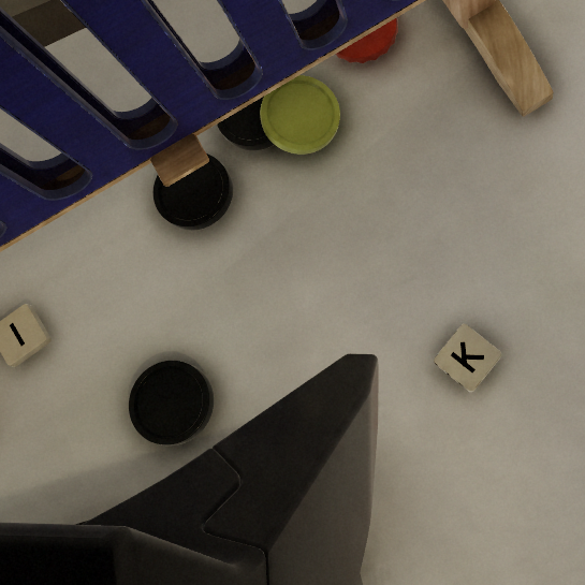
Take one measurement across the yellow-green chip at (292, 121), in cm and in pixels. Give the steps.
Actual size ~ 3.3 cm
Edge pixels: (267, 137), (335, 96)
Size in the image = sqrt((335 - 267)**2 + (137 - 96)**2) = 79 px
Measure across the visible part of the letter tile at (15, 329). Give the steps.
Actual size ~ 2.0 cm
Edge pixels: (6, 316), (33, 354)
Size in the image = sqrt((33 - 6)**2 + (354 - 316)**2) = 47 px
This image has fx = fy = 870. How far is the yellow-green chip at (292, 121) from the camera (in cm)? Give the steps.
Depth = focal length * actual size / size in the image = 870 * 3.3 / 79 = 36.3 cm
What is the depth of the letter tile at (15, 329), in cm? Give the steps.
Depth = focal length * actual size / size in the image = 870 * 2.0 / 47 = 37.0 cm
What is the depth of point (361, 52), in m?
0.36
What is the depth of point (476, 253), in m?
0.34
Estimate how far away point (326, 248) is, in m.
0.35
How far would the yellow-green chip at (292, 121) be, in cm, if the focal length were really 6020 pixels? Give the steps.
Depth = focal length * actual size / size in the image = 6020 * 3.3 / 79 = 251.5 cm
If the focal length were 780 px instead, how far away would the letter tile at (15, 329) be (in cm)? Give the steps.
Depth = focal length * actual size / size in the image = 780 * 2.0 / 47 = 33.2 cm
